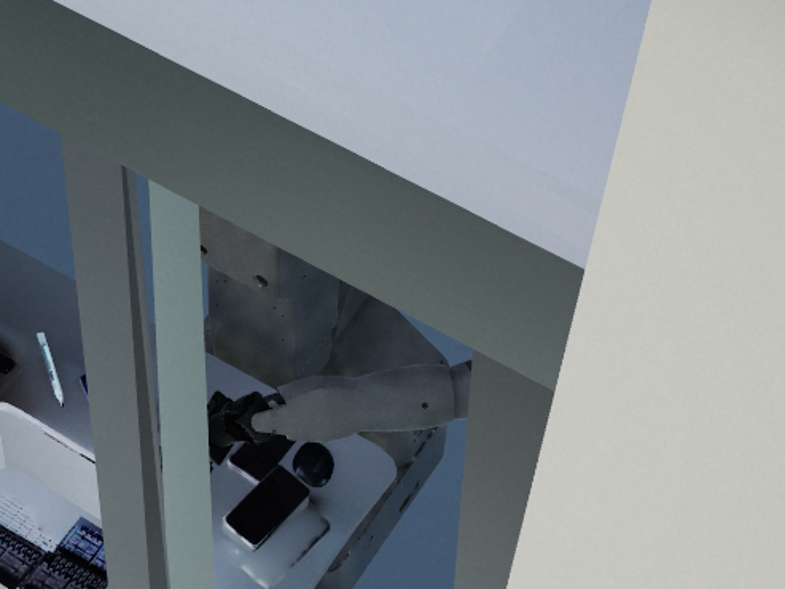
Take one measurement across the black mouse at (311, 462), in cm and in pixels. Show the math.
Real size ≈ 7.7 cm
Edges: (298, 449), (329, 479)
Size in the image = √((329 - 298)² + (479 - 449)²) = 43 px
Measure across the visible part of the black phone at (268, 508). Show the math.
Real size ≈ 8.3 cm
Edges: (250, 490), (283, 523)
Size in the image = √((283 - 250)² + (523 - 490)²) = 47 px
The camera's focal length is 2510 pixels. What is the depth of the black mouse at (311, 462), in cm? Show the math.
Depth = focal length · real size / size in the image = 2510 · 7.7 / 43 = 449.5 cm
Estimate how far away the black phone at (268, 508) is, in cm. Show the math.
Depth = focal length · real size / size in the image = 2510 · 8.3 / 47 = 443.3 cm
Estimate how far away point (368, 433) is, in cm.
486.4
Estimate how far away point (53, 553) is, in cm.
423.3
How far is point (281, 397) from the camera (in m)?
4.101
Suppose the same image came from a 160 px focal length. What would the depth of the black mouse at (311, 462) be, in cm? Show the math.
Depth = focal length · real size / size in the image = 160 · 7.7 / 43 = 28.7 cm
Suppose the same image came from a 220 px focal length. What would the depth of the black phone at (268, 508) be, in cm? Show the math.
Depth = focal length · real size / size in the image = 220 · 8.3 / 47 = 38.9 cm
